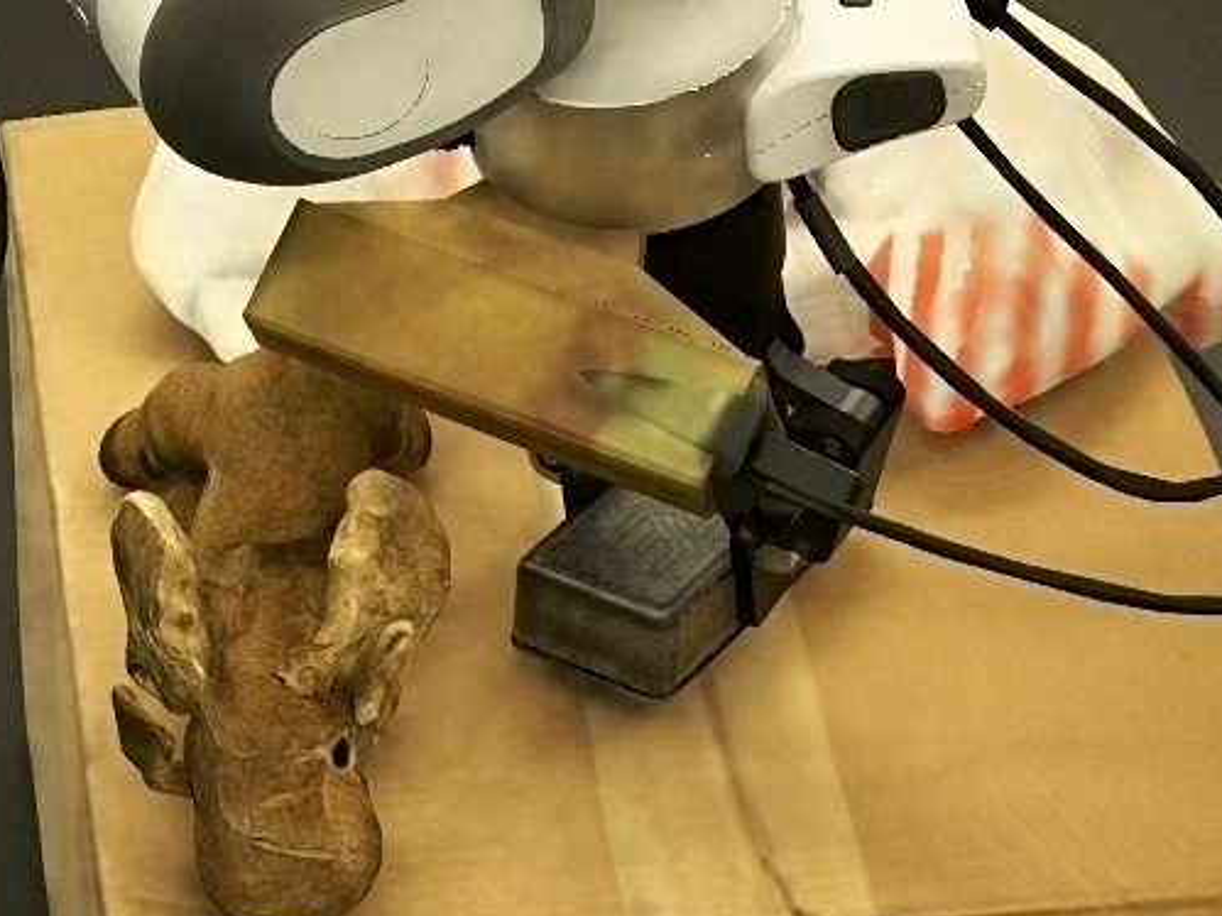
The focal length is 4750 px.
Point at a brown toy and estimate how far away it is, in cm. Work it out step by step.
Location: (231, 623)
Edges: (127, 645), (427, 630)
Apparent span = √((427 - 127)² + (645 - 630)²) = 300 px
Actual span ≈ 8.2 cm
Depth = focal length · actual span / apparent span = 4750 · 8.2 / 300 = 129.8 cm
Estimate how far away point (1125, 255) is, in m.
1.472
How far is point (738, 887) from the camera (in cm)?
127.0
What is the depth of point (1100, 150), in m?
1.479
